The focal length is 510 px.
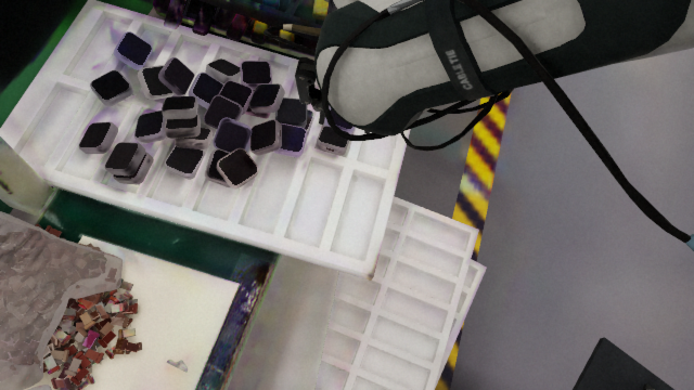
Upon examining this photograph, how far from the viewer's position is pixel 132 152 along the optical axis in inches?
27.81

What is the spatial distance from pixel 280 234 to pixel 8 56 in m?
0.536

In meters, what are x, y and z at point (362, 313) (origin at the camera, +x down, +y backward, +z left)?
(0.259, -1.109, -0.034)

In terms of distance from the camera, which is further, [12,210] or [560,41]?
[12,210]

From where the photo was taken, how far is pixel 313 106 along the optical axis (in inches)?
25.60

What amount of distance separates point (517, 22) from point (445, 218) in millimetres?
989

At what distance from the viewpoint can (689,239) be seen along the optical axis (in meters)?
0.239

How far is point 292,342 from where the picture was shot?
1030 millimetres

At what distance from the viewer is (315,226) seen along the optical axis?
2.420 ft

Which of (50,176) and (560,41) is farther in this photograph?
(50,176)

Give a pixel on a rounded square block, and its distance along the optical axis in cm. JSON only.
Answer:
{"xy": [124, 160], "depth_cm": 70.3}

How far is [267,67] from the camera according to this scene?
808 millimetres

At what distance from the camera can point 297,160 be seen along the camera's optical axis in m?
0.779

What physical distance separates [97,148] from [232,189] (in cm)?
19.5

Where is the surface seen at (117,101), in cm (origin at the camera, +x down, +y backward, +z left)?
(-14.0, -75.9, 34.2)

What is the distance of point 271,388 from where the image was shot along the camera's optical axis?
99.0 cm

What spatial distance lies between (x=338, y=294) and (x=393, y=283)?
0.124 metres

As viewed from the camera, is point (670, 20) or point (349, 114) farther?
point (349, 114)
